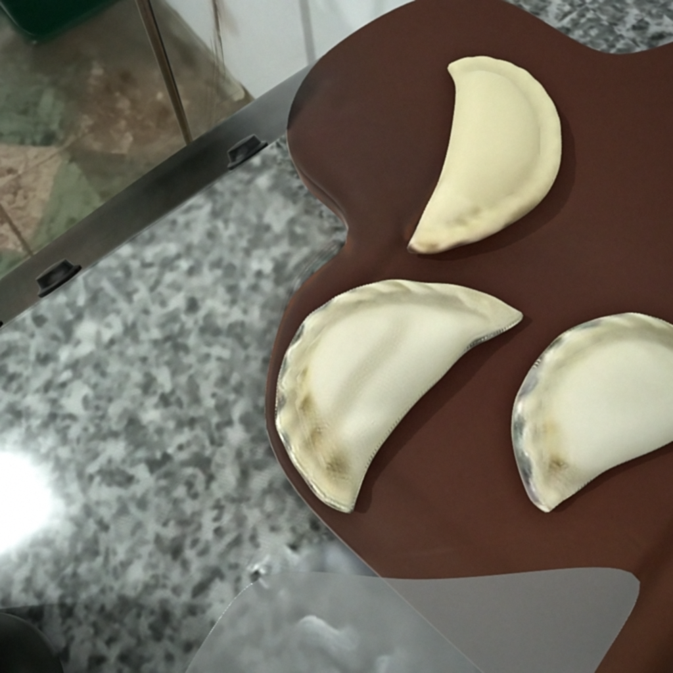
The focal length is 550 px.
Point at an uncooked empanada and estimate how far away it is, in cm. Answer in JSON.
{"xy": [343, 366], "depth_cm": 18.8}
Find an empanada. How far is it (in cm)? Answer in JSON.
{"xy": [511, 142], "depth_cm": 21.7}
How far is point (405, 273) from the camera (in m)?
0.226
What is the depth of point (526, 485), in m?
0.188
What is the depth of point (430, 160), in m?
0.242
